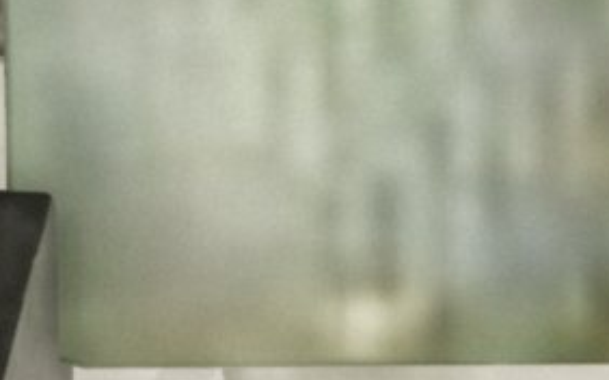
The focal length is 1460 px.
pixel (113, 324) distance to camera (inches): 5
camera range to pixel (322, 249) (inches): 5
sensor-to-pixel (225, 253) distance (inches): 5
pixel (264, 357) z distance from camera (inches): 5
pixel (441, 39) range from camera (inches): 5
